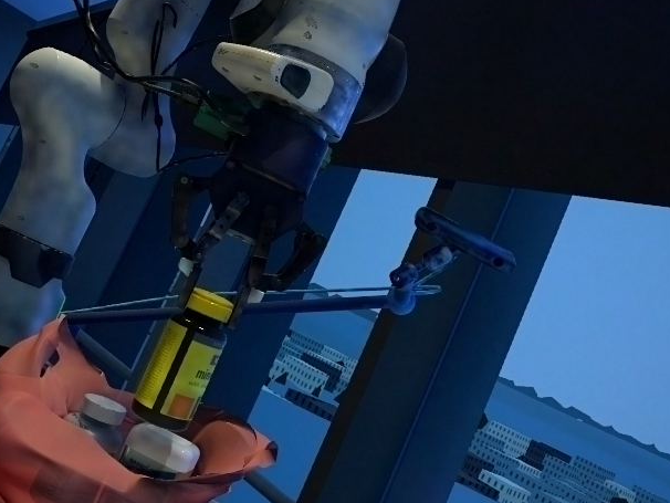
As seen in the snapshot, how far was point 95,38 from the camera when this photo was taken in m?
0.625

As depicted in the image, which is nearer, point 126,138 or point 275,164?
point 275,164

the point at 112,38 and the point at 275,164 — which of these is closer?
the point at 275,164

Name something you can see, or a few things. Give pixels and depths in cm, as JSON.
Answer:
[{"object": "dark bottle", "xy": [171, 398], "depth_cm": 58.3}]

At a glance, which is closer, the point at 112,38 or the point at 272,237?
the point at 272,237

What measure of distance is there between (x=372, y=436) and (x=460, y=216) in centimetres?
53.5

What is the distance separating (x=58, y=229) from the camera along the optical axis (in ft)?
3.284

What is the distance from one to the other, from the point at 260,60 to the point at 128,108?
548 millimetres

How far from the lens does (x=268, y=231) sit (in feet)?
1.988

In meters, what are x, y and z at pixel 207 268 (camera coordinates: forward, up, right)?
(2.456, -0.054, -0.421)

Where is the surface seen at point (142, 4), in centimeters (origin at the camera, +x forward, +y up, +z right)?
(101.3, 33.7, -26.4)

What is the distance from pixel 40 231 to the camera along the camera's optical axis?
0.990m

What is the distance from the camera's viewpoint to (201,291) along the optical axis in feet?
1.970

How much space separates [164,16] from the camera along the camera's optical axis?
1007 millimetres

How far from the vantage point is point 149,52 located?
102.3 centimetres

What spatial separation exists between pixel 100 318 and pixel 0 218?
1.706ft

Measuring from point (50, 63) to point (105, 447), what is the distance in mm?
538

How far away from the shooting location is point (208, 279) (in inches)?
97.06
